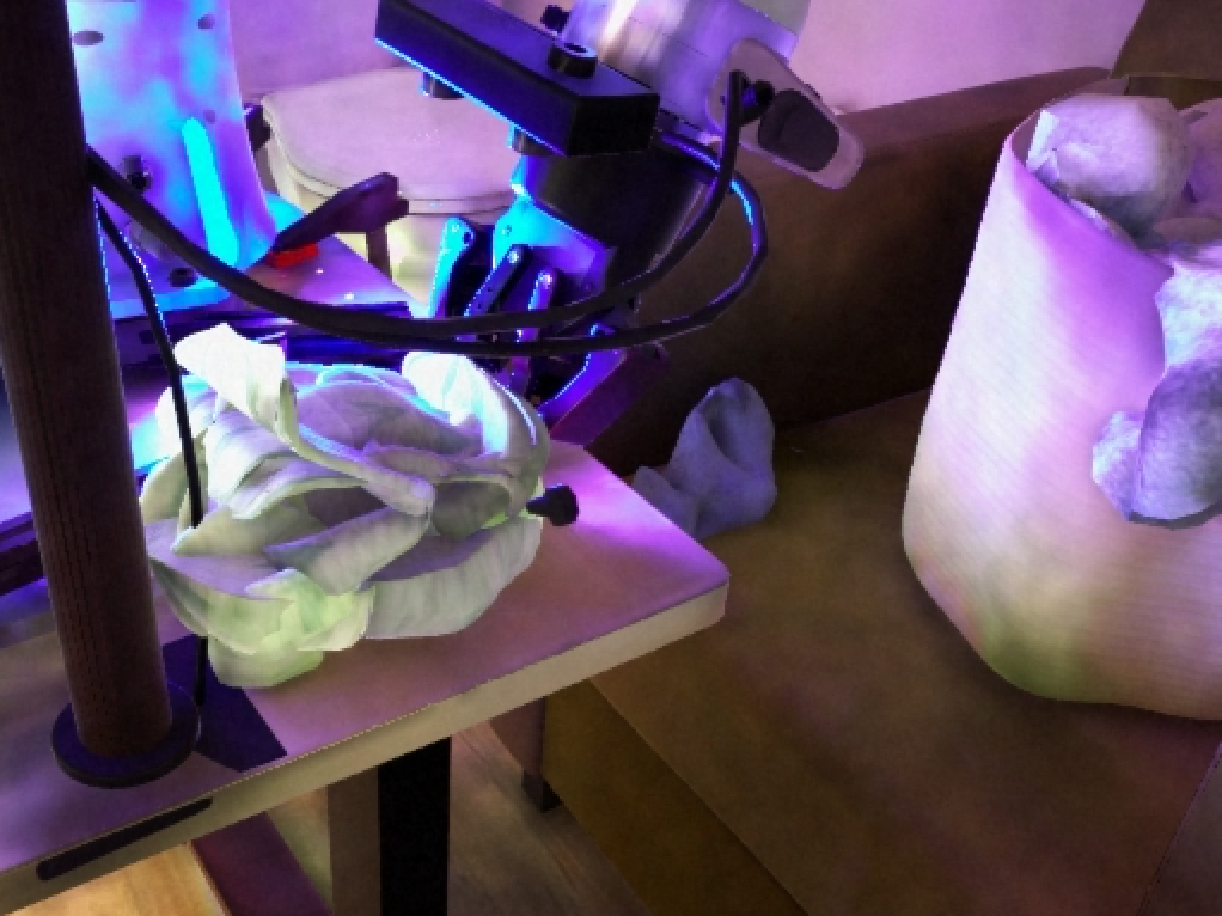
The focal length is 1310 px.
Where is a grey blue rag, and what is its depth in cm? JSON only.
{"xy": [713, 472], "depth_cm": 105.6}
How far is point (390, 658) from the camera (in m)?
0.523
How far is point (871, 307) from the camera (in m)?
1.207
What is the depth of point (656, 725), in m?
1.074
